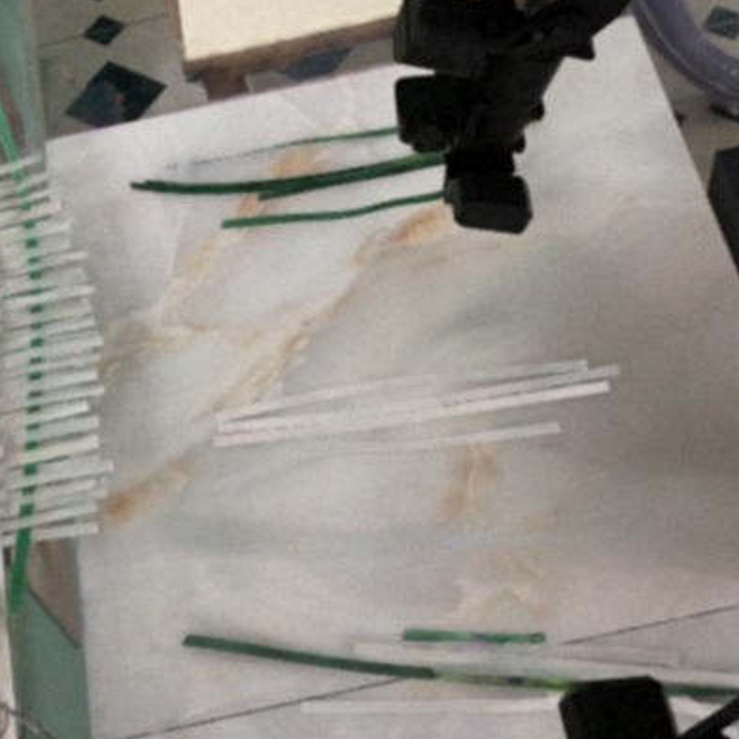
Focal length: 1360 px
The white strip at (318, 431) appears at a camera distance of 1.16m.
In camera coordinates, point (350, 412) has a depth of 1.16m.
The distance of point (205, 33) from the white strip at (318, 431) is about 0.54m.
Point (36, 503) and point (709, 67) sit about 1.22m from each other.
